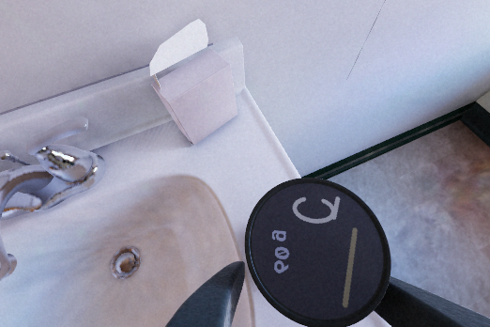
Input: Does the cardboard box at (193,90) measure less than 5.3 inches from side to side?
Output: yep
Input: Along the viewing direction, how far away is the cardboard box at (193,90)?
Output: 203 millimeters
